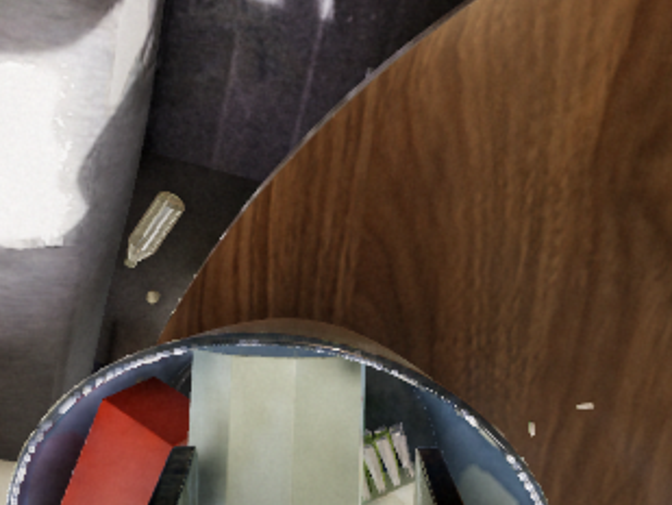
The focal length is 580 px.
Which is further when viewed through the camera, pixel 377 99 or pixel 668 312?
pixel 668 312

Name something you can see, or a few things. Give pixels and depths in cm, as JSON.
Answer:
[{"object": "clear bottle", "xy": [166, 210], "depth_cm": 127.7}]

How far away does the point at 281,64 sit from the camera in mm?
1217

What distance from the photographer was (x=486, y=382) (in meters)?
0.23

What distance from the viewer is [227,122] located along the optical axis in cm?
126.6

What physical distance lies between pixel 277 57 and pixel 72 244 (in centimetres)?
56.5

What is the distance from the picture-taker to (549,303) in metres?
0.22

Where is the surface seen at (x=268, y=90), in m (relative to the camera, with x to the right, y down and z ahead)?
(-0.146, -0.349, 1.238)

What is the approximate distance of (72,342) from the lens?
111.0 cm

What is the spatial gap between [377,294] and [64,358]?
1032 millimetres

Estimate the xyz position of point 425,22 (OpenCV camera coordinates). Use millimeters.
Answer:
(179, -466, 1180)

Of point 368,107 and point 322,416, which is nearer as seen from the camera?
point 322,416

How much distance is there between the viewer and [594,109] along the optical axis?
195mm

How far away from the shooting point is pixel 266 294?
22.5cm

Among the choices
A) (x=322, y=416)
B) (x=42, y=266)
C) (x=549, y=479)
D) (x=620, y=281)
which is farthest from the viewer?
(x=42, y=266)

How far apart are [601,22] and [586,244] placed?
0.07 metres

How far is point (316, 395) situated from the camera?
0.524ft

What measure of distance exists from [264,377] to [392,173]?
3.46 inches
